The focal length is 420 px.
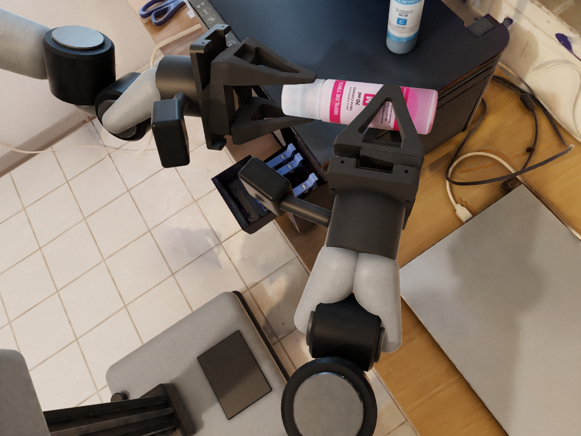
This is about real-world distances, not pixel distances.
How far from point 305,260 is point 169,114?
370 millimetres

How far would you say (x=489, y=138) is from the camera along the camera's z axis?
26.14 inches

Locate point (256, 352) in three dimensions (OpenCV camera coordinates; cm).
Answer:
(-10.1, 39.6, 122.5)

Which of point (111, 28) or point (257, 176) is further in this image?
point (111, 28)

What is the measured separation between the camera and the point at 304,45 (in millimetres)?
554

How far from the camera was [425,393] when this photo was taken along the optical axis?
1.820 feet

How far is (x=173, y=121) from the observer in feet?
1.030

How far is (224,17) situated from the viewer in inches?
23.32

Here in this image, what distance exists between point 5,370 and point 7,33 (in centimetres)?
38.1

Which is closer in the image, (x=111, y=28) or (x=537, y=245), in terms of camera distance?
(x=537, y=245)

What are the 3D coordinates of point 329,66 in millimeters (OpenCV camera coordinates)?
(50, -195, 537)

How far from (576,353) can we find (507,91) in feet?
1.355

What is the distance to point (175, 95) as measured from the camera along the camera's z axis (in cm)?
38.6

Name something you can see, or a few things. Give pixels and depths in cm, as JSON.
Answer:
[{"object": "translucent bottle cap", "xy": [300, 94], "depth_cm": 36.5}, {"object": "blue scissors", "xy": [168, 4], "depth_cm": 85.1}, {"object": "blue ink bottle", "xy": [411, 16], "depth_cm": 46.9}]

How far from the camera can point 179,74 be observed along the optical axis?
1.247 feet

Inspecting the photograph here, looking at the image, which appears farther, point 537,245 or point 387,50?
point 537,245

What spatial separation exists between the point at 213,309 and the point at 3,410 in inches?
32.59

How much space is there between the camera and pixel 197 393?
1208 mm
